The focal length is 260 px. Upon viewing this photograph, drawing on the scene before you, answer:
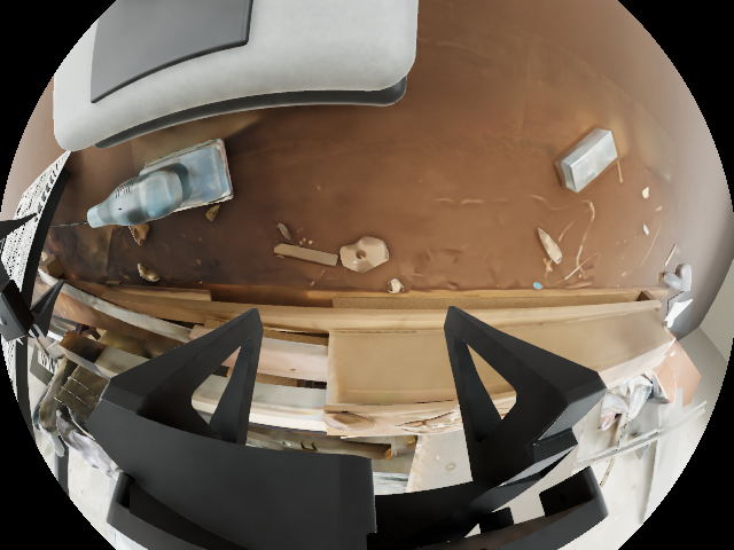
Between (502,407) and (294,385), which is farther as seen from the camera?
(294,385)

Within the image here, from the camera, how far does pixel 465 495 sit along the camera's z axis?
5.8cm

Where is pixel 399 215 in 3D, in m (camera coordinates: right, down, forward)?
(0.054, -0.097, 0.411)

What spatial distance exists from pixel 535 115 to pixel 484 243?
10.29 inches

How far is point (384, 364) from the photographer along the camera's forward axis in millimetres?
376

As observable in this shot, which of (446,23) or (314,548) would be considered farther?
(446,23)

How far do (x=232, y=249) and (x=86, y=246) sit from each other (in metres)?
0.488

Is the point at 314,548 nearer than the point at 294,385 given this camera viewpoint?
Yes

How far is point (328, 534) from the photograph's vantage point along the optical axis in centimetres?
2.3

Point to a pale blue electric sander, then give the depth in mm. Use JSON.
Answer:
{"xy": [196, 179], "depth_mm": 313}

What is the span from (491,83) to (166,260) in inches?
26.96

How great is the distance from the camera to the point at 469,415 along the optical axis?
0.288ft

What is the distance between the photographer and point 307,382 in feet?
2.009

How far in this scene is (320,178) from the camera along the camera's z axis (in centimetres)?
37.0

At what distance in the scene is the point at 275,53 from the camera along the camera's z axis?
136 millimetres

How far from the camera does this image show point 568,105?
0.966 ft

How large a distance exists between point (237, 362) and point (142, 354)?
32.30 inches

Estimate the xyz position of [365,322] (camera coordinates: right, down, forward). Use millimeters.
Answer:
(-3, 80, 424)
